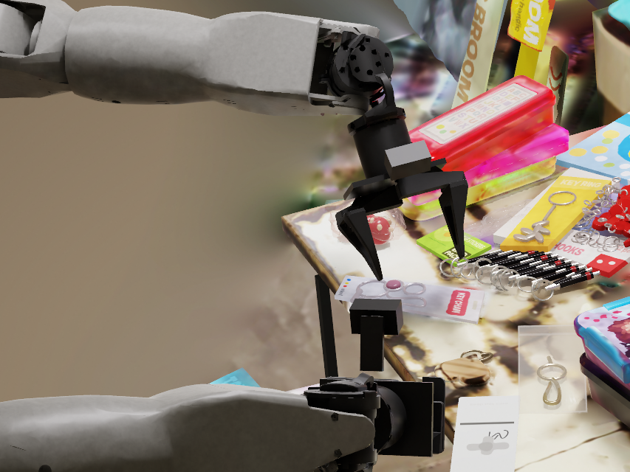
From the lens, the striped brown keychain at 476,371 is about 2.68 m away.
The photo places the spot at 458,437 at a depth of 2.59 m.
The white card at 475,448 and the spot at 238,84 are 0.47 m apart.
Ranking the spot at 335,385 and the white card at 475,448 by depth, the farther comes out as the white card at 475,448.
